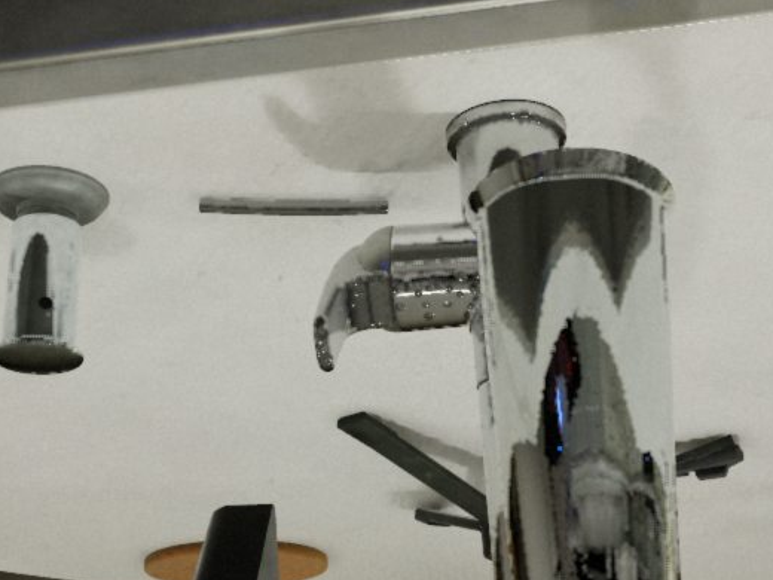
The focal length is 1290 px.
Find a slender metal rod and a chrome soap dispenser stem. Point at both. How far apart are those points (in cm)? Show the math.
Slender metal rod: at (283, 207), depth ≈ 59.0 cm
Chrome soap dispenser stem: at (24, 342), depth ≈ 52.8 cm
Difference across the image ≈ 11.6 cm
Depth difference = 59.0 - 52.8 = 6.2 cm
Straight-line distance = sqrt(difference across the image^2 + depth difference^2) = sqrt(11.6^2 + 6.2^2) = 13.2 cm
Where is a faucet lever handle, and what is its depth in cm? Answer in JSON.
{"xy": [370, 281], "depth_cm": 50.1}
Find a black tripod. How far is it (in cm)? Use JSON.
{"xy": [454, 493], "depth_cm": 94.7}
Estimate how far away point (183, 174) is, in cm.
56.7
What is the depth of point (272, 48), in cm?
50.4
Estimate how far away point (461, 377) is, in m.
0.822
